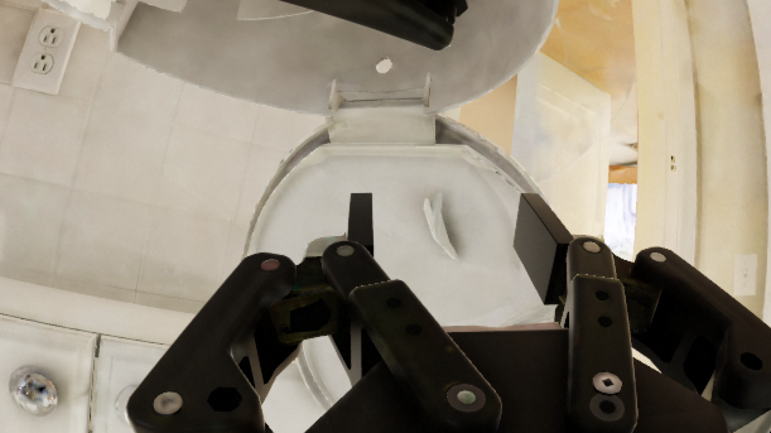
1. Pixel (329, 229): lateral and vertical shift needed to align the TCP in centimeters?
5.0 left, 7.1 down
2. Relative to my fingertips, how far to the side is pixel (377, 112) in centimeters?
2.1 left
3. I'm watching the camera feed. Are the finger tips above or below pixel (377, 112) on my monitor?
below
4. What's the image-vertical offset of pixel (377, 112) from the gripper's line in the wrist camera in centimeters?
0.8 up
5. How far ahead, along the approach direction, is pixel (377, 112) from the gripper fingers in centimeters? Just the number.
11.1
